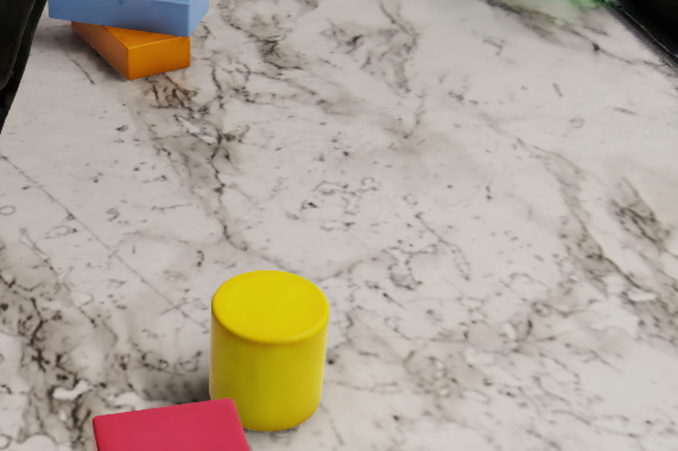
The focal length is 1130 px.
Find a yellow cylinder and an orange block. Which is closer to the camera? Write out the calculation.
Yellow cylinder: pixel (272, 329), depth ≈ 27.7 cm
Orange block: pixel (152, 52), depth ≈ 44.9 cm
Compare the depths: 27.7 < 44.9
Answer: yellow cylinder
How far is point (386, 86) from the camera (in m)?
0.453
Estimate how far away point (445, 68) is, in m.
0.467
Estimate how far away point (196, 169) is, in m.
0.398
